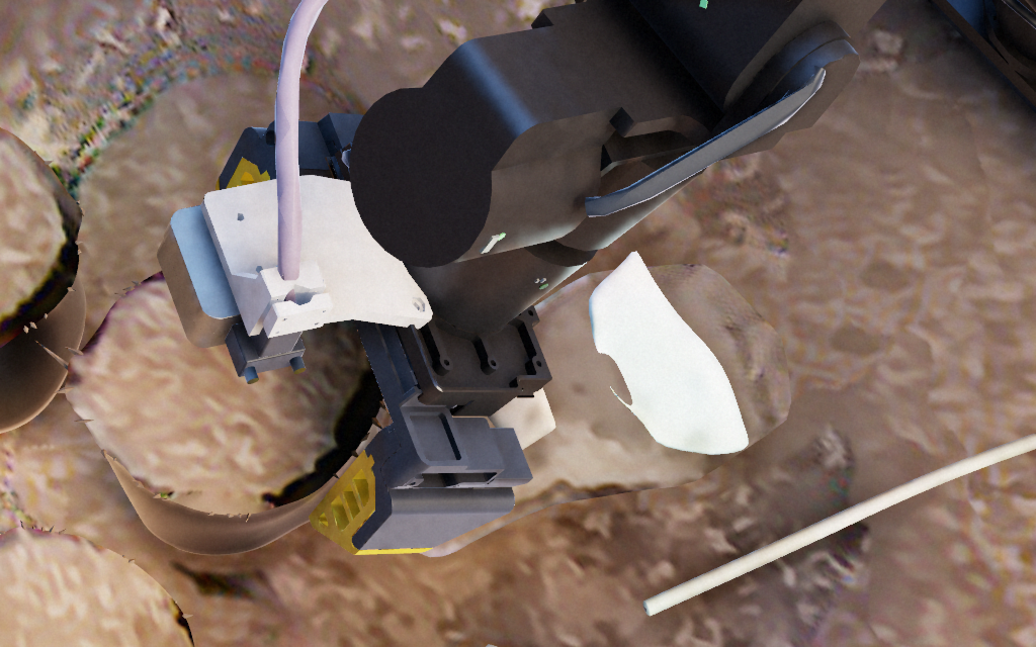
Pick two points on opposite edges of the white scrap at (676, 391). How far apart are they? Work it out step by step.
Actual span: about 8.0 cm
Endpoints: (598, 286), (723, 453)
Apparent span = sqrt((723 - 598)^2 + (453 - 286)^2) = 209 px
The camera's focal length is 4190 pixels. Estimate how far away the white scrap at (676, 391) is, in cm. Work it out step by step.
Distance = focal length * actual span / apparent span = 4190 * 8.0 / 209 = 160.4 cm
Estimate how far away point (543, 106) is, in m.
1.287
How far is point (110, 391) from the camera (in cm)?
145.3
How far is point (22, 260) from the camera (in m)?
1.470
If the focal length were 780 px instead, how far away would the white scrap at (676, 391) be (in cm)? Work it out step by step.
Distance = focal length * actual span / apparent span = 780 * 8.0 / 209 = 29.9 cm
